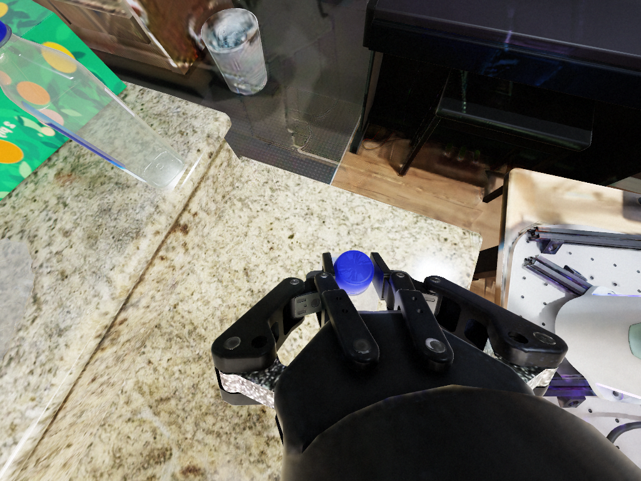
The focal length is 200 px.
Operator: 16 inches — is the piano bench at (572, 126) closer than that to the camera?
A. No
B. Yes
Robot: A
Operator: the clear bottle at (37, 74) or the gray bin at (228, 39) nearer to camera
A. the gray bin
B. the clear bottle
Robot: B
Operator: How far back from the lens is the surface at (637, 422)?
A. 3.2 inches
B. 1.7 inches
C. 6.2 inches
D. 12.0 inches
Robot: D
Operator: Between the surface at (303, 374) and the surface at (318, 198), which is nearer the lens?
A. the surface at (318, 198)
B. the surface at (303, 374)
Robot: B
Operator: is the surface at (3, 32) nearer to camera compared to the surface at (104, 424)
A. No
B. Yes
Robot: B
Operator: Find the depth of the surface at (65, 336).
A. 9.7 inches
B. 18.4 inches
Robot: A
